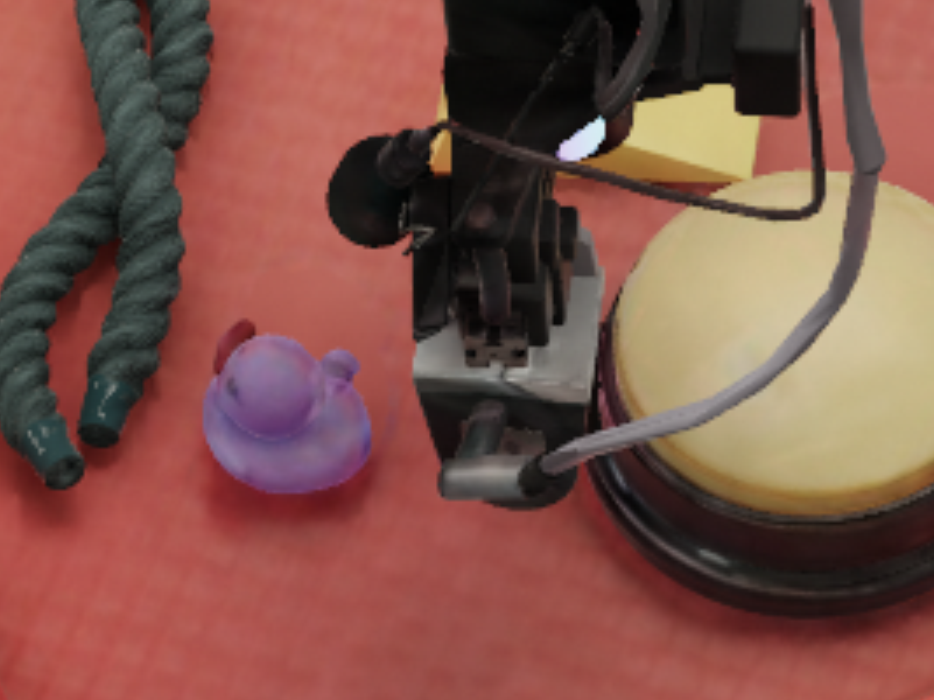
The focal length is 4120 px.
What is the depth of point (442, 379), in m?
0.686
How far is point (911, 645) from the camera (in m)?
0.747
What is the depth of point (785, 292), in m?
0.748
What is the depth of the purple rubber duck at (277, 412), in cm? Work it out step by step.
True size ≈ 3.2 cm
Edges: (207, 390), (370, 441)
Size in pixels = √((370 - 207)² + (441 - 390)²) = 171 px
Distance from the camera = focal length · true size / size in pixels = 4120 · 3.2 / 171 = 77.1 cm
